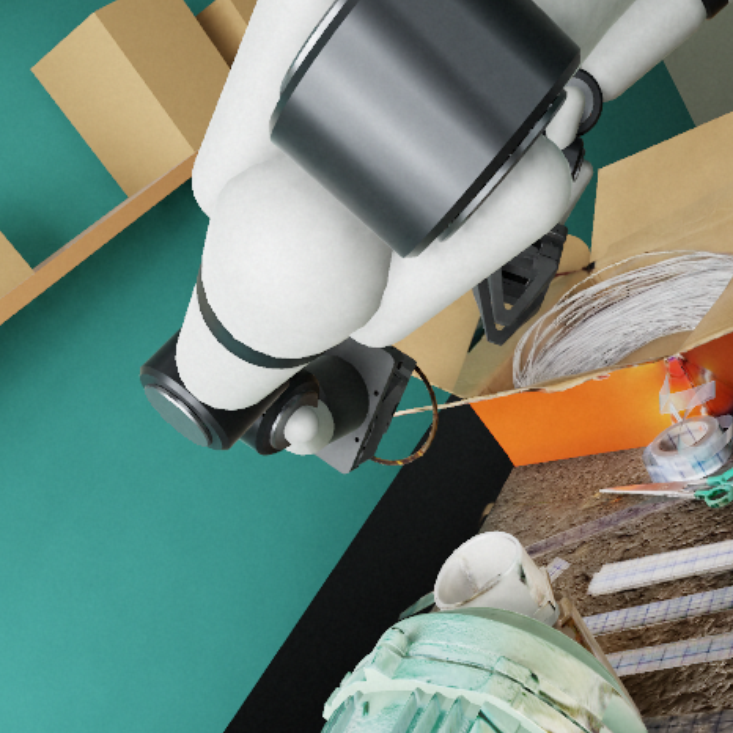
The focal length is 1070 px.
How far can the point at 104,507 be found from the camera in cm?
158.0

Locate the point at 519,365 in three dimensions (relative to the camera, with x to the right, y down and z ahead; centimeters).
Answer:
(18.7, 0.0, 130.4)

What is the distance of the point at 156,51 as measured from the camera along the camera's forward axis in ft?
5.552

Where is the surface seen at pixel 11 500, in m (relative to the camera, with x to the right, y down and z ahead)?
(-0.472, 0.185, 1.483)

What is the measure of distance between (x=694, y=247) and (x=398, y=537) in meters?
0.751

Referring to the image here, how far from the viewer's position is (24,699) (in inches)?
55.03

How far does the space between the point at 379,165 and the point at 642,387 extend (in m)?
0.769

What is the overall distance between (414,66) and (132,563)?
135.9cm

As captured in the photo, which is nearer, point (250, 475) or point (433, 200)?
point (433, 200)

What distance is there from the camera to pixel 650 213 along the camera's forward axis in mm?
1367

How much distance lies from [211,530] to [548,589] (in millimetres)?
1059

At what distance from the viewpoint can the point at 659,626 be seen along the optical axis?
2.741 feet

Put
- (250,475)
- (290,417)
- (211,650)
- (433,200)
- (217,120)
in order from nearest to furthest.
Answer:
(433,200) < (217,120) < (290,417) < (211,650) < (250,475)

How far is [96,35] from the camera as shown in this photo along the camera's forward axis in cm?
164.8

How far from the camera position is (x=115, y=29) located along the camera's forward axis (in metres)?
1.647

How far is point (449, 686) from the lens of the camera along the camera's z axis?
1.865ft

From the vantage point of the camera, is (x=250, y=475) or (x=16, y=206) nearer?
(x=16, y=206)
